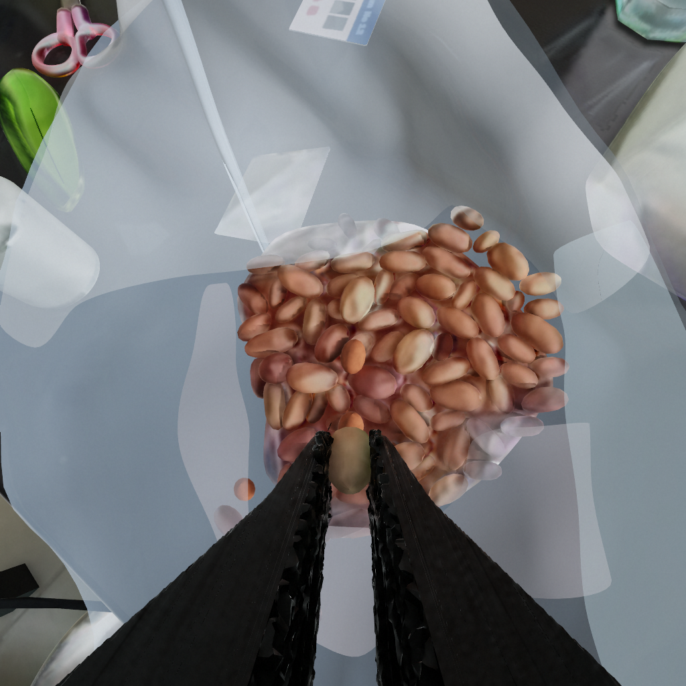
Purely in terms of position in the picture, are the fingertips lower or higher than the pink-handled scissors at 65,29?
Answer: lower
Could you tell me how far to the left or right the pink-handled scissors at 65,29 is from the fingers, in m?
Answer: left 0.189 metres
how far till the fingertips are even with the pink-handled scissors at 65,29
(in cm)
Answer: ~21.7 centimetres
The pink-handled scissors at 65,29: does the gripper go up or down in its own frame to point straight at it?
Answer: up
